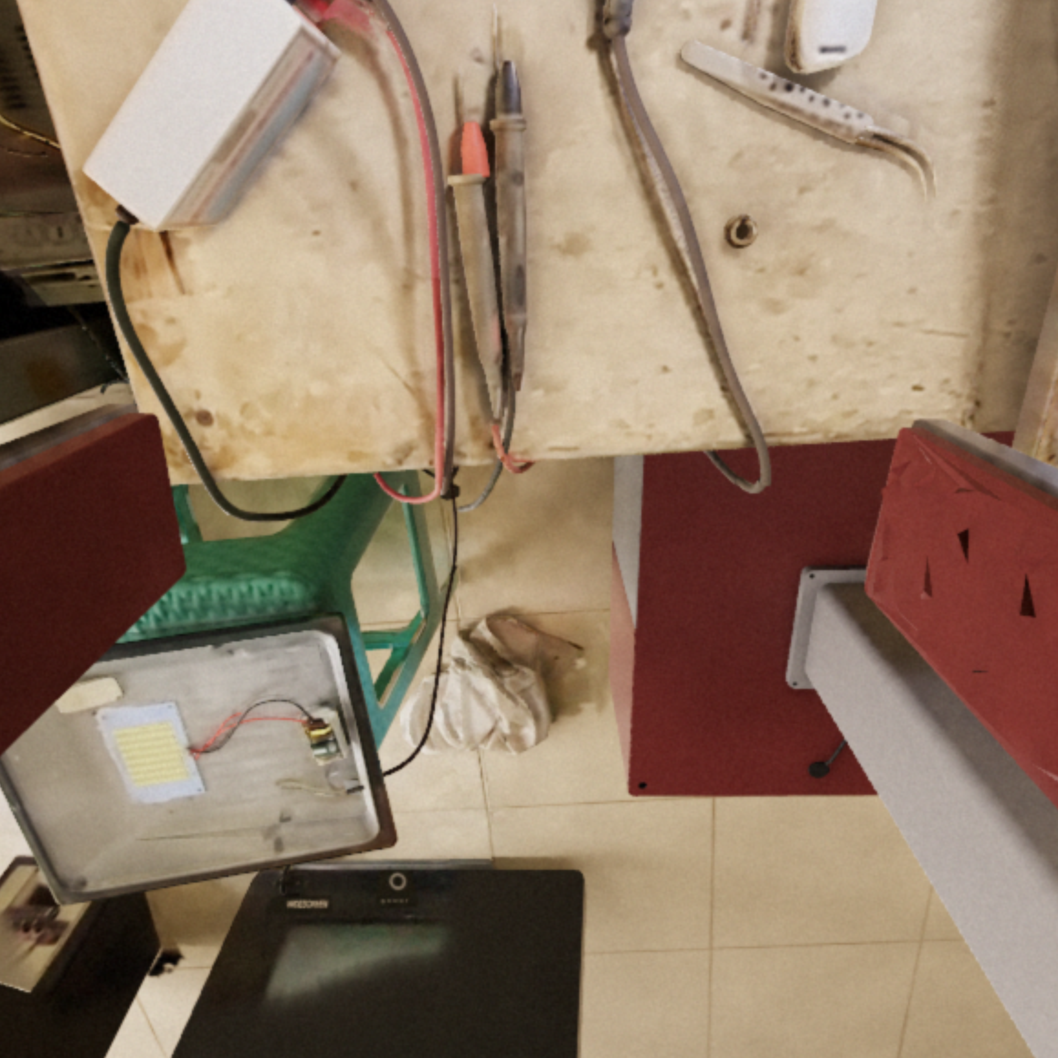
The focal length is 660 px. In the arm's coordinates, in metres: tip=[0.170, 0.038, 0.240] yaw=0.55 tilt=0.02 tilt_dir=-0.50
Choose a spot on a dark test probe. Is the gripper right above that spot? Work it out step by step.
Dark test probe: pixel (508, 247)
Going straight down, the gripper lands at: (527, 286)
Offset right in the picture ≈ -0.008 m
Offset up in the picture ≈ 0.017 m
Picture right, in the arm's axes = (cos(yaw), sin(yaw)) = (cos(0.55), sin(0.55)) = (0.853, 0.523)
Picture up, in the arm's axes = (-sin(yaw), cos(yaw)) = (-0.523, 0.853)
Move = offset right × picture right + offset up × picture up = -0.008 × (0.853, 0.523) + 0.017 × (-0.523, 0.853) = (-0.016, 0.010) m
New position = tip + move = (0.170, 0.038) + (-0.016, 0.010) = (0.154, 0.048) m
Length of the move = √((-0.016)² + 0.010²) = 0.019 m
Lined up (within 0.02 m)? 0.019 < 0.02, so yes
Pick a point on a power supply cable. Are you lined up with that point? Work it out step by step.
Power supply cable: pixel (143, 359)
Going straight down, the gripper lands at: (527, 286)
Offset right in the picture ≈ -0.177 m
Offset up in the picture ≈ -0.034 m
Picture right, in the arm's axes = (cos(yaw), sin(yaw)) = (cos(0.55), sin(0.55)) = (0.853, 0.523)
Picture up, in the arm's axes = (-sin(yaw), cos(yaw)) = (-0.523, 0.853)
Move = offset right × picture right + offset up × picture up = -0.177 × (0.853, 0.523) + (-0.034) × (-0.523, 0.853) = (-0.133, -0.122) m
New position = tip + move = (0.170, 0.038) + (-0.133, -0.122) = (0.037, -0.084) m
Length of the move = √((-0.133)² + (-0.122)²) = 0.180 m
Lined up (within 0.02 m)? 0.180 ≥ 0.02, so no
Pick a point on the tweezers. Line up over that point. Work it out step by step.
Tweezers: pixel (755, 83)
Going straight down, the gripper lands at: (527, 286)
Offset right in the picture ≈ 0.093 m
Offset up in the picture ≈ 0.083 m
Picture right, in the arm's axes = (cos(yaw), sin(yaw)) = (cos(0.55), sin(0.55)) = (0.853, 0.523)
Picture up, in the arm's axes = (-sin(yaw), cos(yaw)) = (-0.523, 0.853)
Move = offset right × picture right + offset up × picture up = 0.093 × (0.853, 0.523) + 0.083 × (-0.523, 0.853) = (0.036, 0.119) m
New position = tip + move = (0.170, 0.038) + (0.036, 0.119) = (0.206, 0.157) m
Length of the move = √(0.036² + 0.119²) = 0.124 m
Lined up already (within 0.02 m)? 0.124 ≥ 0.02, so no
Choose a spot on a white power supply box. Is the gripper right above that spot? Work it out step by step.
White power supply box: pixel (205, 145)
Going straight down, the gripper lands at: (527, 286)
Offset right in the picture ≈ -0.117 m
Offset up in the picture ≈ 0.053 m
Picture right, in the arm's axes = (cos(yaw), sin(yaw)) = (cos(0.55), sin(0.55)) = (0.853, 0.523)
Picture up, in the arm's axes = (-sin(yaw), cos(yaw)) = (-0.523, 0.853)
Move = offset right × picture right + offset up × picture up = -0.117 × (0.853, 0.523) + 0.053 × (-0.523, 0.853) = (-0.128, -0.016) m
New position = tip + move = (0.170, 0.038) + (-0.128, -0.016) = (0.042, 0.022) m
Length of the move = √((-0.128)² + (-0.016)²) = 0.129 m
Lined up (within 0.02 m)? 0.129 ≥ 0.02, so no
